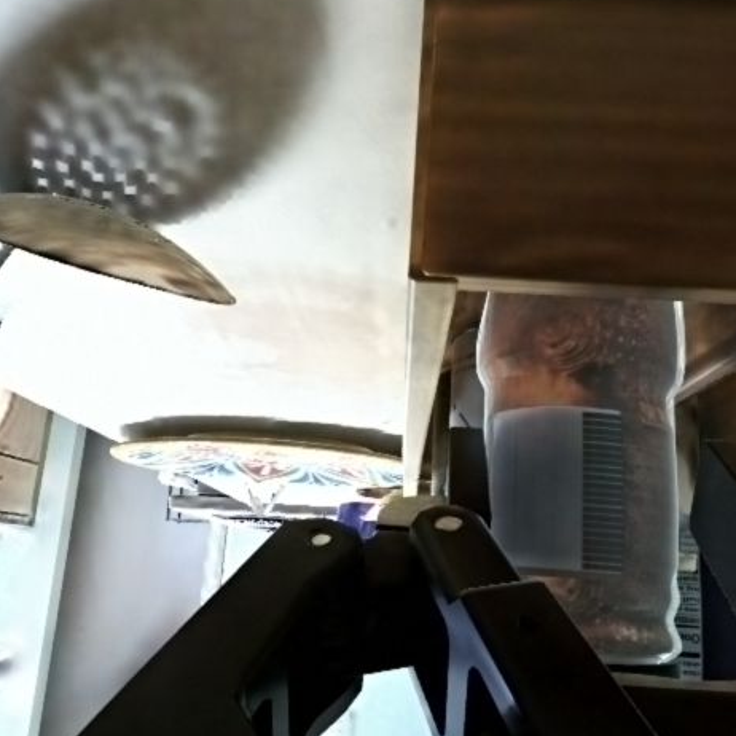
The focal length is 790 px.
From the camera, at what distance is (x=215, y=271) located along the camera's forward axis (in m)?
0.268

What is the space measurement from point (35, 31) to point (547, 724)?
0.146 m

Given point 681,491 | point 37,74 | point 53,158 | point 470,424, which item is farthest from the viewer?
point 681,491

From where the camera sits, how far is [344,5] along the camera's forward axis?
0.446ft

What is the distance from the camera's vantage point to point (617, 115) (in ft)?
0.394

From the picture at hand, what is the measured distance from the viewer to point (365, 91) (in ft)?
0.525

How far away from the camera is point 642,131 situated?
4.69 inches

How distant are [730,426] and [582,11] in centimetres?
23.1

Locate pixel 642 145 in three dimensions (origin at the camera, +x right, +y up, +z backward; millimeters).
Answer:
(42, 34, -119)

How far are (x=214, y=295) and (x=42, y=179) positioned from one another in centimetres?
7.7

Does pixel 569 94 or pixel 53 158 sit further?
pixel 53 158

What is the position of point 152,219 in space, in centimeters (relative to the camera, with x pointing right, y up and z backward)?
(-6.2, 4.3, -23.0)

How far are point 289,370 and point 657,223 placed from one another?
0.963 ft

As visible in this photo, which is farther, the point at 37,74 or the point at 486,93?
the point at 37,74

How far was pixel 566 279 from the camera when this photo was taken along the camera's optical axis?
4.50 inches

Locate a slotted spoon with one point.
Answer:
(34, 257)

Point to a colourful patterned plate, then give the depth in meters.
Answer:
(201, 456), 0.697 meters

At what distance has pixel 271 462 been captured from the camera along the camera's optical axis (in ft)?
2.348

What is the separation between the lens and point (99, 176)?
20.6 cm
